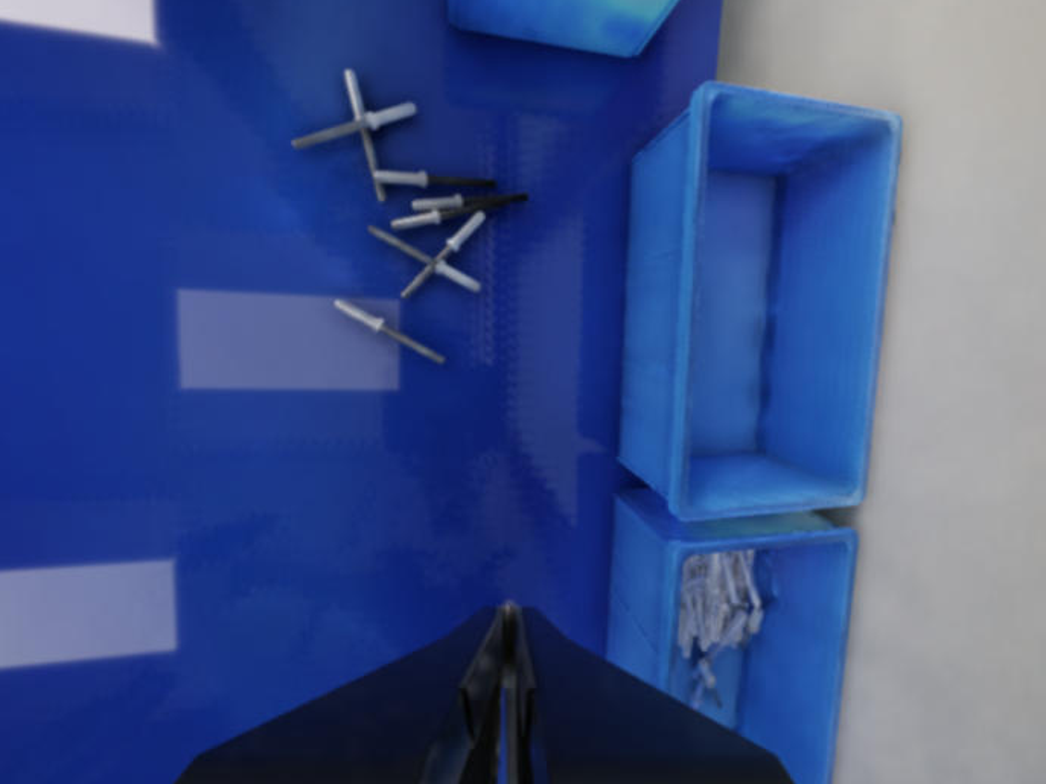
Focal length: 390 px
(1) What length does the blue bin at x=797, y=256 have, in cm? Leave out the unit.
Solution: 14.6
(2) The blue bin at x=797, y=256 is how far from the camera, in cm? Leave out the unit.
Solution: 17.6
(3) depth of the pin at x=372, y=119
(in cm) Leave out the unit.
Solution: 14.6
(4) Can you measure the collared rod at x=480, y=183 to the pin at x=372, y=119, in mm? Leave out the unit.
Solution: 45
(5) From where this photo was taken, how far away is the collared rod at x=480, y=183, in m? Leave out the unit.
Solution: 0.159
